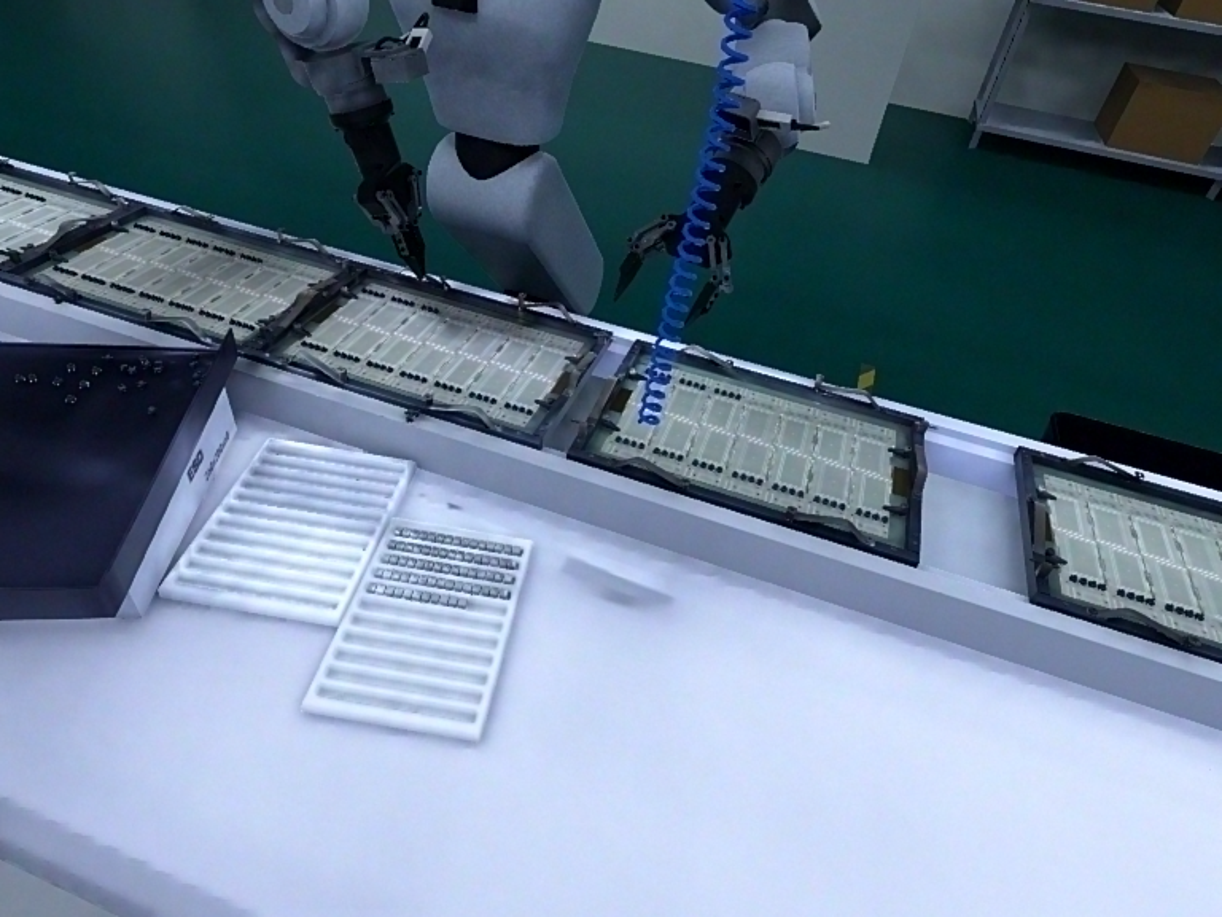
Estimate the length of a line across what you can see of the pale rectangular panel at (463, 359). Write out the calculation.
Real size ≈ 30.5 cm
Edges: (324, 320), (553, 385)
Apparent size = √((553 − 324)² + (385 − 320)²) = 238 px
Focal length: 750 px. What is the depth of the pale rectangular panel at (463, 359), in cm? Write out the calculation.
Depth = focal length × real size ÷ apparent size = 750 × 30.5 ÷ 238 = 96.1 cm
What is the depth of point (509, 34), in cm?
90.4
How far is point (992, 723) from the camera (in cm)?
67.6
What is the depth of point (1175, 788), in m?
0.65
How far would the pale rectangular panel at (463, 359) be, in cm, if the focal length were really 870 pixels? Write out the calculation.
Depth = focal length × real size ÷ apparent size = 870 × 30.5 ÷ 238 = 111.5 cm
